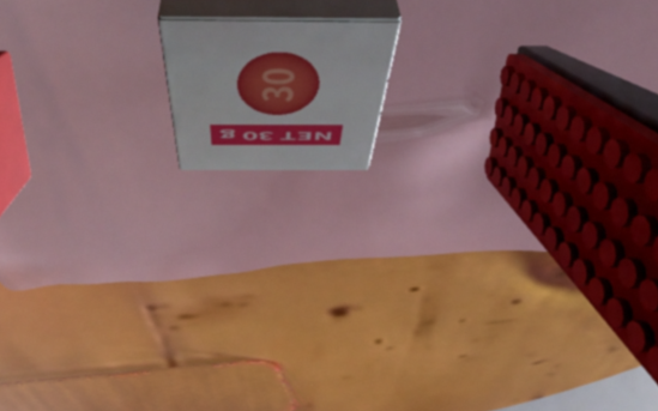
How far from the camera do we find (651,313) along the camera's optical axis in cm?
6.4

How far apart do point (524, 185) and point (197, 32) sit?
0.197ft

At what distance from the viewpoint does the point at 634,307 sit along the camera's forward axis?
6.7 centimetres

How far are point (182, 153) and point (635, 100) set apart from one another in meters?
0.088

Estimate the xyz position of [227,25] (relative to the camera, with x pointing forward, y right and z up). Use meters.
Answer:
(0.104, -0.018, 0.032)

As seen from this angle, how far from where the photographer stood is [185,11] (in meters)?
0.103

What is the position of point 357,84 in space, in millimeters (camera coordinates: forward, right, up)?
(118, 5, 24)

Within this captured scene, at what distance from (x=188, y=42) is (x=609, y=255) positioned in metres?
0.075

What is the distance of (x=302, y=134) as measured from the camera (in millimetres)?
128

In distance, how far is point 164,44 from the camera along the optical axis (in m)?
0.106

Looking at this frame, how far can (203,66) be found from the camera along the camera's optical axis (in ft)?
0.364

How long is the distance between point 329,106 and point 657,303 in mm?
74

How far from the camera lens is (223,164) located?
13.3 cm

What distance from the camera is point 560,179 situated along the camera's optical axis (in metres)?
0.082
